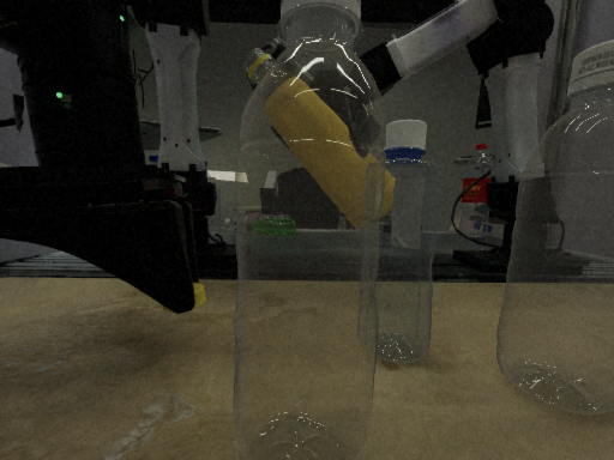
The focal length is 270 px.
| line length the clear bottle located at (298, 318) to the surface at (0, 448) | 17.5 cm |
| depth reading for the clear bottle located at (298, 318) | 8.6 cm |
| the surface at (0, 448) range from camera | 13.1 cm |
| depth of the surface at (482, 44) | 45.7 cm |
